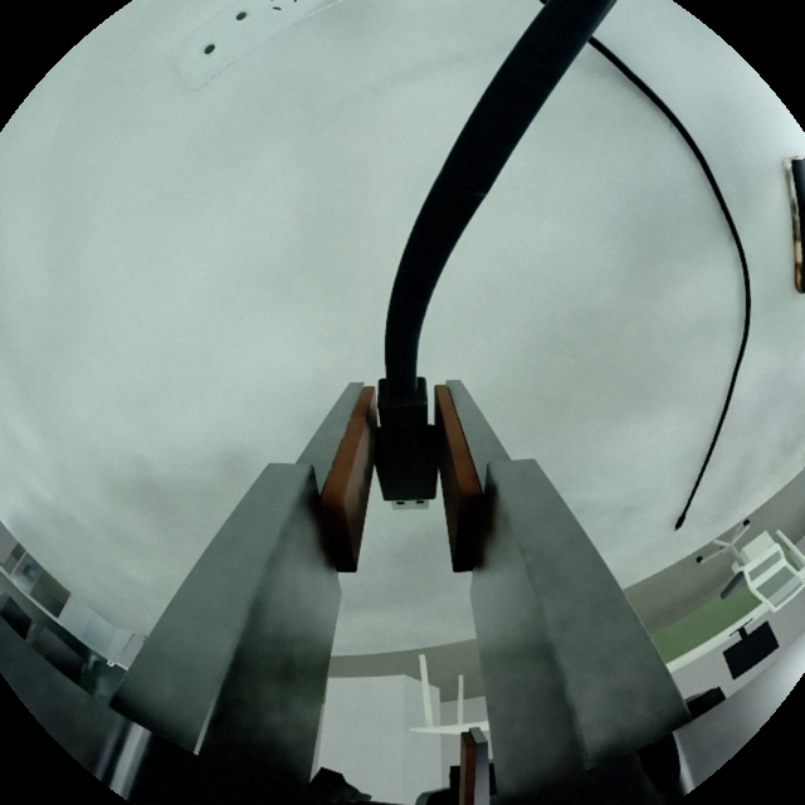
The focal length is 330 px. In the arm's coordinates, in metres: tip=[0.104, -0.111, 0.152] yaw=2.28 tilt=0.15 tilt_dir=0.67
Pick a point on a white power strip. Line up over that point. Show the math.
White power strip: at (196, 84)
Going straight down, the gripper lands at: (407, 297)
Error right in the picture ≈ -0.137 m
Error up in the picture ≈ 0.177 m
Picture right, in the arm's axes = (cos(yaw), sin(yaw)) = (cos(2.28), sin(2.28)) = (-0.651, 0.759)
Picture up, in the arm's axes = (-sin(yaw), cos(yaw)) = (-0.759, -0.651)
Move = error right × picture right + error up × picture up = -0.137 × (-0.651, 0.759) + 0.177 × (-0.759, -0.651) = (-0.045, -0.219) m
Target = tip + move = (0.104, -0.111) + (-0.045, -0.219) = (0.059, -0.330) m
Distance to move = √((-0.045)² + (-0.219)²) = 0.224 m
Already lined up (within 0.02 m)? 0.224 ≥ 0.02, so no
